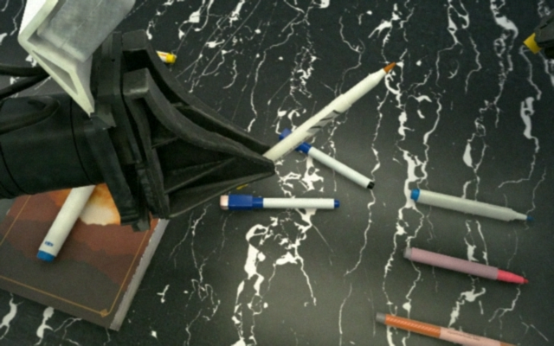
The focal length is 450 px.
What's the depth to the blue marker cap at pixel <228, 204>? I'd say 42.3 centimeters.
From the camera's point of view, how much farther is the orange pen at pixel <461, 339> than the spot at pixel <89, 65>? I'd say 14.4 centimeters.
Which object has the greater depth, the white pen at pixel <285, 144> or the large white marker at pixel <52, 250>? The large white marker is farther.
